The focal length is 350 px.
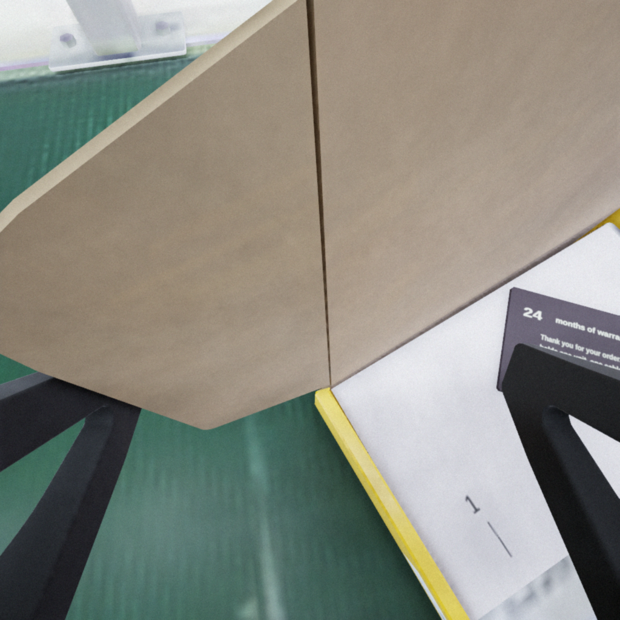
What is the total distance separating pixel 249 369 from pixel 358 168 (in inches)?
2.30

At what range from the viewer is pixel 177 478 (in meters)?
0.187

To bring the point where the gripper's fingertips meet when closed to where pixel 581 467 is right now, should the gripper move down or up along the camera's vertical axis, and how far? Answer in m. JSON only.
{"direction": "down", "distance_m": 0.017}

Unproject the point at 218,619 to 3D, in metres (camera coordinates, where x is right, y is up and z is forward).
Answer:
(-0.044, -0.147, 0.165)

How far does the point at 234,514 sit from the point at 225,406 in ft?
0.356

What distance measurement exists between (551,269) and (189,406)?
18.3cm

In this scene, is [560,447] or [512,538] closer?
[560,447]

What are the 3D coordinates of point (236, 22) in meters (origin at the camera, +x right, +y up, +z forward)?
(-0.066, 0.257, 0.311)

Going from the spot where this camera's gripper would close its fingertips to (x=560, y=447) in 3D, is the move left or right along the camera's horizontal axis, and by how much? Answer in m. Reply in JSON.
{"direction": "right", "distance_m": 0.046}

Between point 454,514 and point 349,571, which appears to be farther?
point 349,571

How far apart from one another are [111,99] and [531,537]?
39.0 cm

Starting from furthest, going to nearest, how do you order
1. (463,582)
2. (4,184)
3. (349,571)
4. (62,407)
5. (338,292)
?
(4,184) > (349,571) > (463,582) > (338,292) > (62,407)

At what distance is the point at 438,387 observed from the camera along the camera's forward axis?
158 mm

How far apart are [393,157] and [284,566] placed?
0.194 meters

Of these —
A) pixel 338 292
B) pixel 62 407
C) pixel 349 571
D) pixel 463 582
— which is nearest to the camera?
pixel 62 407

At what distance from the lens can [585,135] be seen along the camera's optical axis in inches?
3.28

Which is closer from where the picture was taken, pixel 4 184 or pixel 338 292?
pixel 338 292

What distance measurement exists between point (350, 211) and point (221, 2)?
387 millimetres

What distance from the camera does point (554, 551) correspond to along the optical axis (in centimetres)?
13.6

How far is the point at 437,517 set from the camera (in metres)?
0.140

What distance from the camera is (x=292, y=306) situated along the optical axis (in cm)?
7.3

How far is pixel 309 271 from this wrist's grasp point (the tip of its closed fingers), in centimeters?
2.9

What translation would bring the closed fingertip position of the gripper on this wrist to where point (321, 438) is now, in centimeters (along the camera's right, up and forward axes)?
(0.3, -5.8, 10.8)

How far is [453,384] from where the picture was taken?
15.8cm

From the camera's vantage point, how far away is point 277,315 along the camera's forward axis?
7.3 cm

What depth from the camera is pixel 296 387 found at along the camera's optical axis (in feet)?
0.415

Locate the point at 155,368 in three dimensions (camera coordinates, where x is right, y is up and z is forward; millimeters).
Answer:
(-29, -11, 66)
